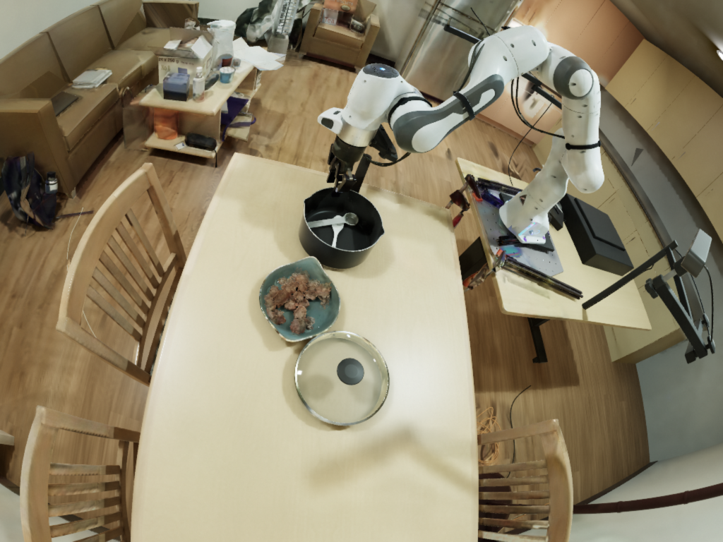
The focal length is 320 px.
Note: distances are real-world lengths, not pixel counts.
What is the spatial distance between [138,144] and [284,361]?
6.362 ft

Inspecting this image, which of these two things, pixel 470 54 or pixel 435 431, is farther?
pixel 435 431

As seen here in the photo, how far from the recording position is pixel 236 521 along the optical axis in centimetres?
43.8

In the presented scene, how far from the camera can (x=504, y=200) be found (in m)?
1.089

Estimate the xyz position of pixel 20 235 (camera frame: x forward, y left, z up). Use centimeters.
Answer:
(110.4, 201.7, 21.1)

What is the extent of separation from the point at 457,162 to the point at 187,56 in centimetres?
161.8

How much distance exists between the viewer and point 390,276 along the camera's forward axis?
84.8 centimetres

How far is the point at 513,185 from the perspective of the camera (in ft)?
4.193

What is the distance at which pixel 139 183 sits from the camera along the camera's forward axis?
64.2 centimetres

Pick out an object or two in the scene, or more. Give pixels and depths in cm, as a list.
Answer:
- backpack [22,197]: 97.5 cm
- black pot [371,222]: 86.5 cm
- glass pot lid [350,392]: 60.1 cm
- chair [133,185]: 62.2 cm

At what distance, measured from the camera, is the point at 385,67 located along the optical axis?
1.792 ft

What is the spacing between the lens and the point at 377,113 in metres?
0.591

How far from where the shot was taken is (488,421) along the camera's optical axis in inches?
60.97

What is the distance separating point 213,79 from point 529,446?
9.693 ft

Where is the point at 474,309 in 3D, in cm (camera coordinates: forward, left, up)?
(192.4, -71.0, -24.3)

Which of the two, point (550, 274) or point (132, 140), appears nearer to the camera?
point (550, 274)

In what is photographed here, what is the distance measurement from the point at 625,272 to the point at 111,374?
2514 mm
